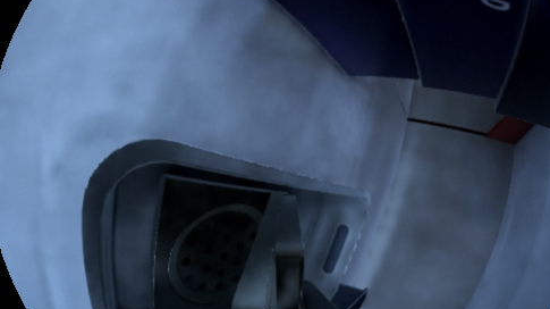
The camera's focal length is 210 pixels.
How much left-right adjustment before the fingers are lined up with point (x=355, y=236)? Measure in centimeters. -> It comes to 6.4 centimetres right.
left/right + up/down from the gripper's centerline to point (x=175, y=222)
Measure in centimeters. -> Slide 5.3 centimetres left and 1.8 centimetres up.
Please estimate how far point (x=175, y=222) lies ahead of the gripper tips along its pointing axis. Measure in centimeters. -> 2.4 centimetres forward.
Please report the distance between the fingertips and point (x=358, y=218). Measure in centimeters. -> Estimated at 13.1 centimetres.
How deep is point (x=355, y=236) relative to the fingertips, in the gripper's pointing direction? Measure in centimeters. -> 11.0 centimetres along the approach axis.
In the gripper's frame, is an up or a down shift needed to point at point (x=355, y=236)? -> It's down.
